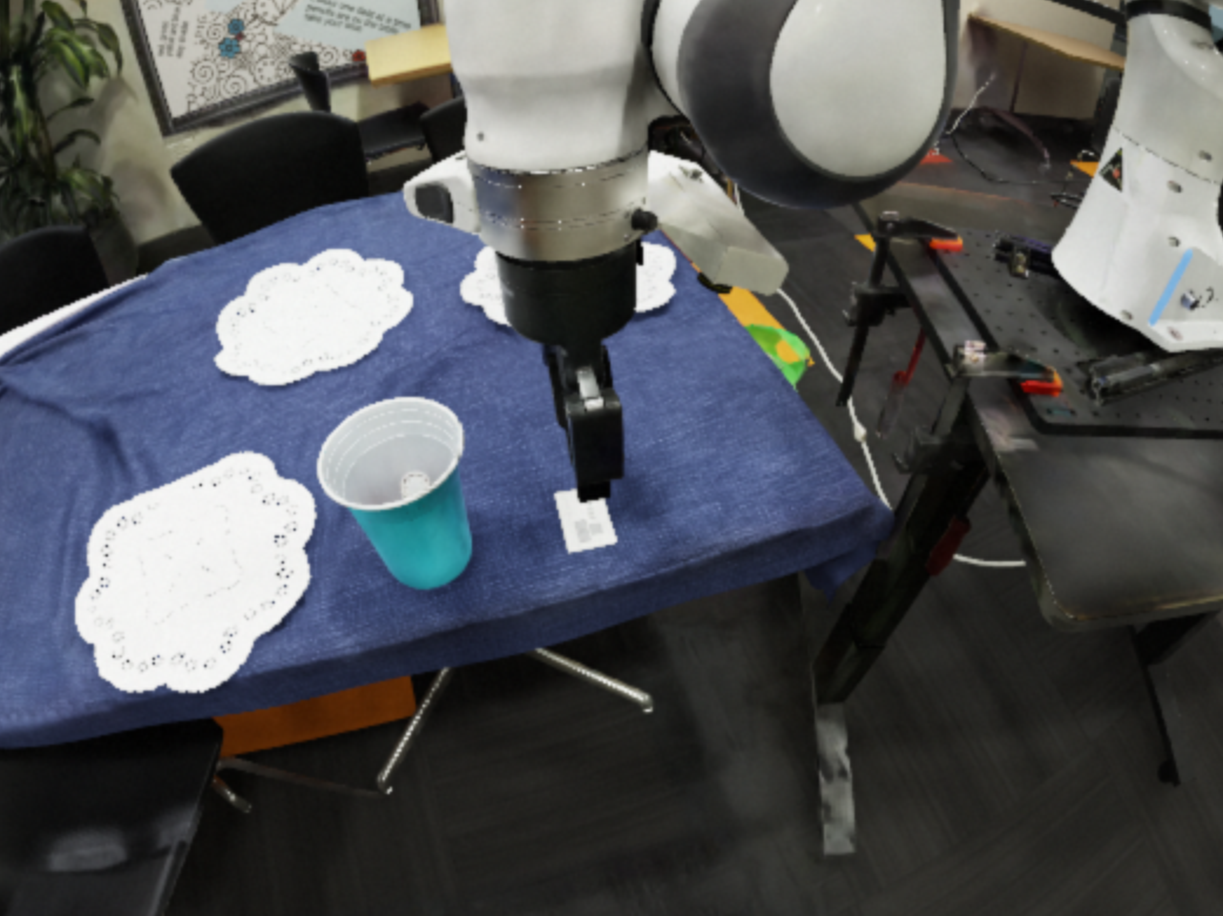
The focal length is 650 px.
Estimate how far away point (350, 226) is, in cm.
88.7
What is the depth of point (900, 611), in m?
0.774
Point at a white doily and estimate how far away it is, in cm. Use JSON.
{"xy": [343, 341], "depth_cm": 68.4}
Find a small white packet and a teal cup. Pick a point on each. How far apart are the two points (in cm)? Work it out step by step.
Small white packet: pixel (585, 520), depth ≈ 49.3 cm
Teal cup: pixel (423, 520), depth ≈ 40.1 cm
Difference in the image plane ≈ 10.4 cm
Depth difference = 49.3 − 40.1 = 9.2 cm
Distance = √(difference in the image plane² + depth difference²) = √(10.4² + 9.2²) = 13.9 cm
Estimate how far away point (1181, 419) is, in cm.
37.6
